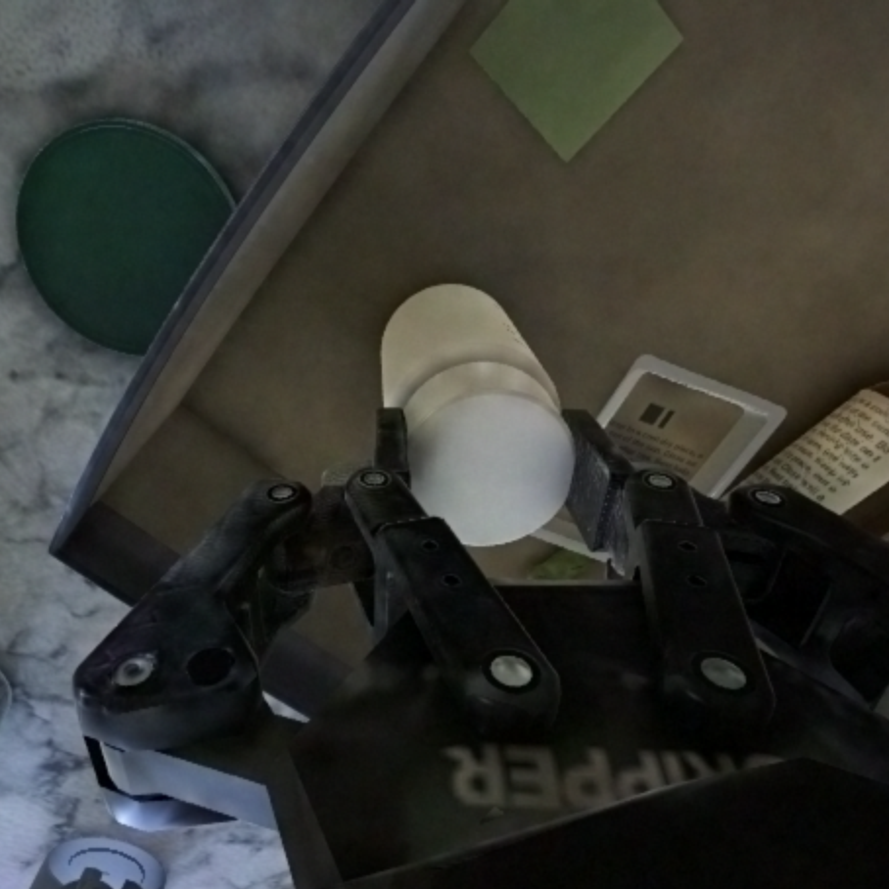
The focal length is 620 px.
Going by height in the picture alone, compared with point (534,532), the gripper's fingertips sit higher.
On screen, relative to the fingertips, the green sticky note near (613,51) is higher.
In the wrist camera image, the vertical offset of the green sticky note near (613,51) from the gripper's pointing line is 98 millimetres up.
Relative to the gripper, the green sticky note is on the right.
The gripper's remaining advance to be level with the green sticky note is 99 millimetres.
